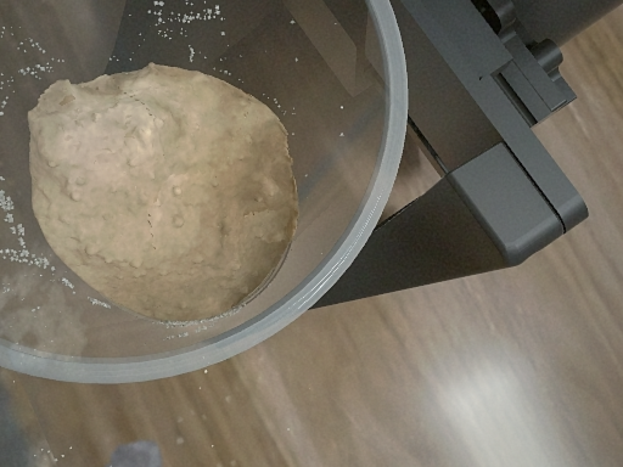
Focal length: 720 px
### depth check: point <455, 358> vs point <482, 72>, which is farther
Point <455, 358>

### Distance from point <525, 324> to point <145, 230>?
About 5.0 in

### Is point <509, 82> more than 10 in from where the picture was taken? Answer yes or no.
No

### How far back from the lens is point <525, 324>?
About 9.4 in

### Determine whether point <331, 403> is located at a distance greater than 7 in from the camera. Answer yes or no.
Yes

